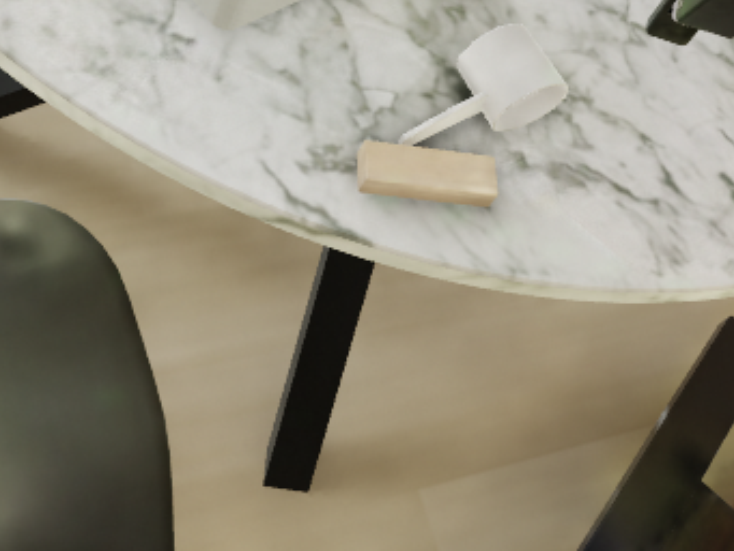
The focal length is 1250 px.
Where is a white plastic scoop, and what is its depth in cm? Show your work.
Position in the image: (509, 80)
Edges: (423, 139), (544, 53)
Apparent size = sqrt((544 - 423)^2 + (139 - 53)^2) = 148 px
Actual size ≈ 8.4 cm
Depth = focal length * actual size / apparent size = 1250 * 8.4 / 148 = 70.9 cm
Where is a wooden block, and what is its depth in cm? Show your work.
Position in the image: (463, 181)
Edges: (357, 165), (496, 182)
Apparent size = sqrt((496 - 357)^2 + (182 - 165)^2) = 140 px
Actual size ≈ 7.7 cm
Depth = focal length * actual size / apparent size = 1250 * 7.7 / 140 = 68.8 cm
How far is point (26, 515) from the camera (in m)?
0.794
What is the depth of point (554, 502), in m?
1.425
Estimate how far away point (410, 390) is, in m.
1.440
